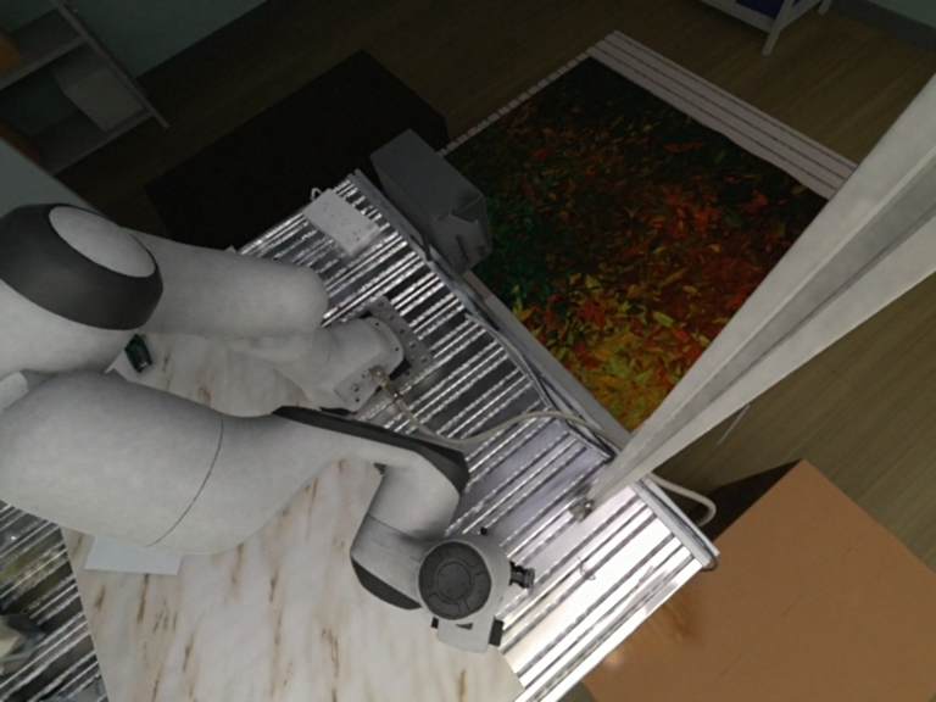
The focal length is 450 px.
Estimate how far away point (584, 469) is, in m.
0.84
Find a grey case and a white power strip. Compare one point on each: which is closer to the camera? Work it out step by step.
Grey case: at (435, 209), depth ≈ 99.3 cm
White power strip: at (330, 222), depth ≈ 113.7 cm
Comparison: 99.3 < 113.7
Closer: grey case
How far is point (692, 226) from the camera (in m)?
1.11
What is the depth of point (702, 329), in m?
1.00
